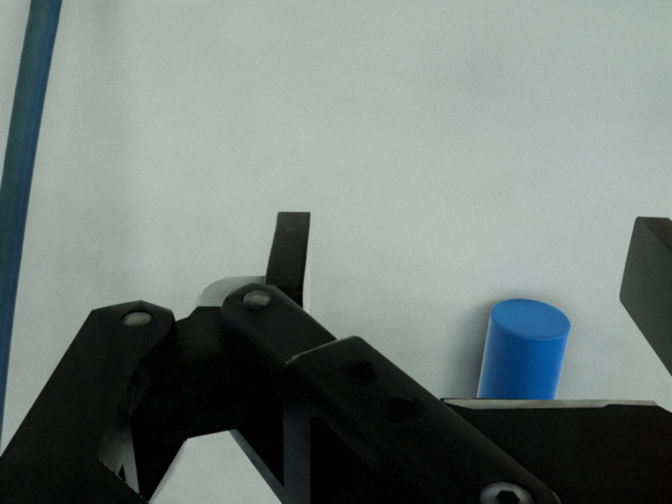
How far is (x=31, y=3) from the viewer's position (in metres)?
0.208

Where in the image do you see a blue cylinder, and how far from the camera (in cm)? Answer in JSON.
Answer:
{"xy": [539, 339], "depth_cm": 26.6}

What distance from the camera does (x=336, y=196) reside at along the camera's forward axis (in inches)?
10.74

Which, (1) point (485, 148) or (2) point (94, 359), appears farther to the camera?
(1) point (485, 148)

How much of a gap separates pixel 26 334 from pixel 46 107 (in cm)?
9.5

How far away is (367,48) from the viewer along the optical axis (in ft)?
0.819

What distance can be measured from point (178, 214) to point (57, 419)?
0.186 m

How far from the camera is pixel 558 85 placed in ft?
0.840

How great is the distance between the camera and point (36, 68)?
209mm

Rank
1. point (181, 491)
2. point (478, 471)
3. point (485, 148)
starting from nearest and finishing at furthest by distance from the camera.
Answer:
point (478, 471), point (485, 148), point (181, 491)

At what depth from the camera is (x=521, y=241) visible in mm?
282

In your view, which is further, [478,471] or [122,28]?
[122,28]

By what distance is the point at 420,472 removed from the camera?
8.1 cm

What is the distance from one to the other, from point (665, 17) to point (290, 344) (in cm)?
20.1

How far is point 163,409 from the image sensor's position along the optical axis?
4.61 inches

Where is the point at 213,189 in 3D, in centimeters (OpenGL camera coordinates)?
(-4.5, 2.3, -27.1)

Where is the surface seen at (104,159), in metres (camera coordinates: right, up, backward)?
(-0.082, 0.033, -0.265)

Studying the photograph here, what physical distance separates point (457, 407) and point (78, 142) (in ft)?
0.660
